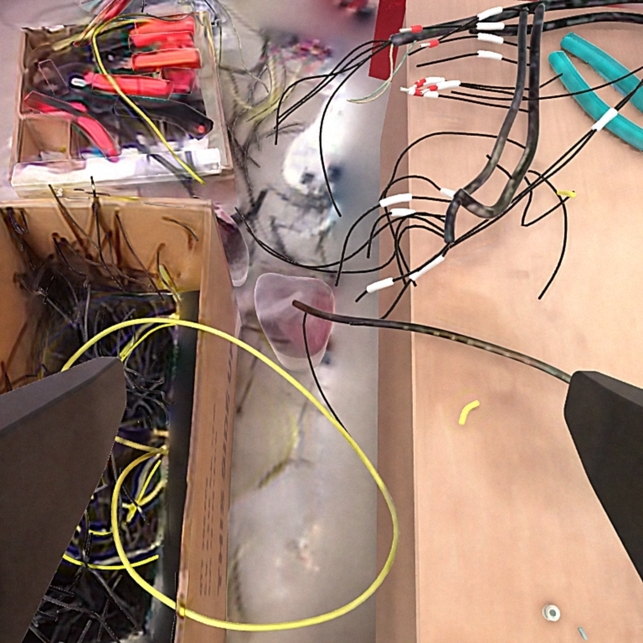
distance between the black wire harness at column 301, row 306 and the teal handled pliers at column 594, row 61 (cm):
37.3
excess range of the teal handled pliers at column 594, row 61 relative to the black wire harness at column 301, row 306 (cm):
9.8
sensor-to-spot at column 109, row 30 distance (cm):
83.0
the spot at column 76, row 367 distance from viewpoint (cm):
9.9
